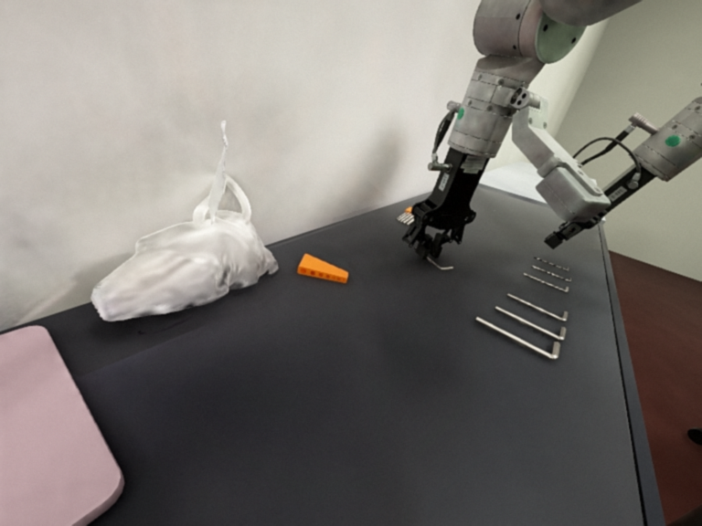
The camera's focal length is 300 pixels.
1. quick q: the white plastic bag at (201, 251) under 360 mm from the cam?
yes
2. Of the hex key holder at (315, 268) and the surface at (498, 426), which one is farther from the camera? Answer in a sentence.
I think the hex key holder at (315, 268).
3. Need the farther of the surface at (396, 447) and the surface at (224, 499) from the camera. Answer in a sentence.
My answer is the surface at (396, 447).
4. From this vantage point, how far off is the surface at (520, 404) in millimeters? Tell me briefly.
Close to 237 mm.
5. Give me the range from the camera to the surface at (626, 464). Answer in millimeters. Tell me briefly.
Approximately 208 mm.
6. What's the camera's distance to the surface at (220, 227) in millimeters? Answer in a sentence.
The surface at (220, 227) sits about 260 mm away.
